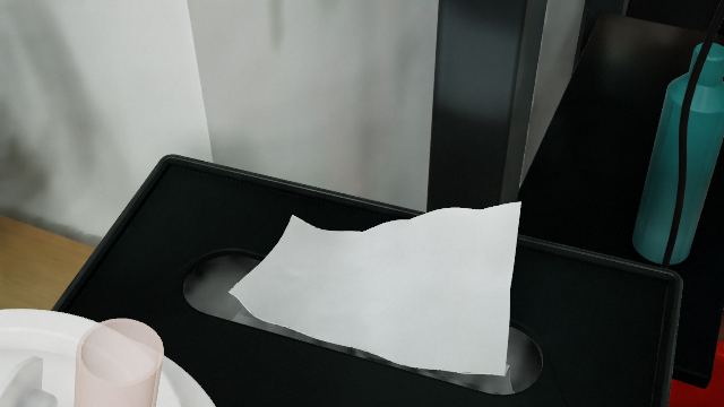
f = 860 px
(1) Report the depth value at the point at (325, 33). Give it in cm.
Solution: 45.4 cm
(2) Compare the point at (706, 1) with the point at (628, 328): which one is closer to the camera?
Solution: The point at (628, 328)
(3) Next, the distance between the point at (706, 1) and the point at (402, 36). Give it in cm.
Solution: 74.0 cm
